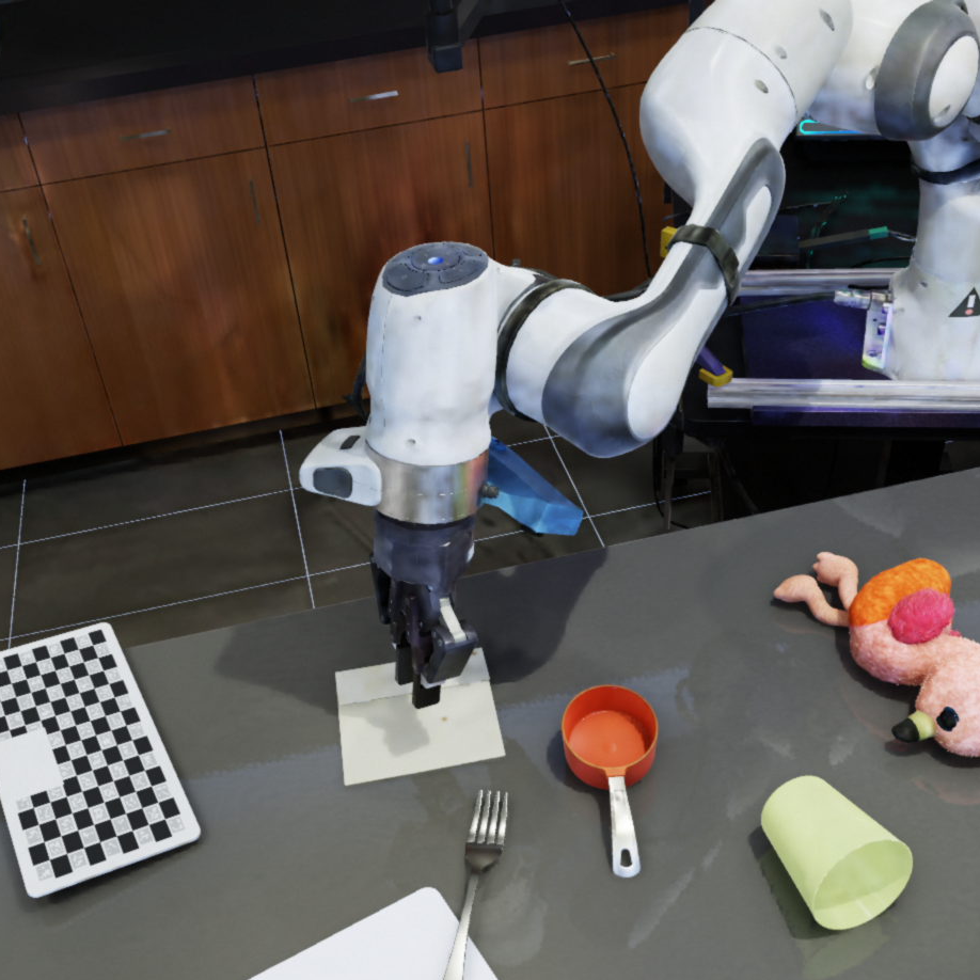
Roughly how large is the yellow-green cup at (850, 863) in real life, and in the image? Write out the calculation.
True span ≈ 10.3 cm
Edge pixels: (800, 777), (879, 913)
Span in pixels = √((879 - 800)² + (913 - 777)²) = 157 px
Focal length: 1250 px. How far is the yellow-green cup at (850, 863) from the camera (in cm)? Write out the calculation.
Depth = focal length · true span / span in pixels = 1250 · 10.3 / 157 = 82.0 cm
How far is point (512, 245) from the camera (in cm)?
274.4
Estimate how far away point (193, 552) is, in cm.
266.1
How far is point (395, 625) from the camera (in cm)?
96.6
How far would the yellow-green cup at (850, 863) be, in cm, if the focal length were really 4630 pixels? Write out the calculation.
Depth = focal length · true span / span in pixels = 4630 · 10.3 / 157 = 303.8 cm
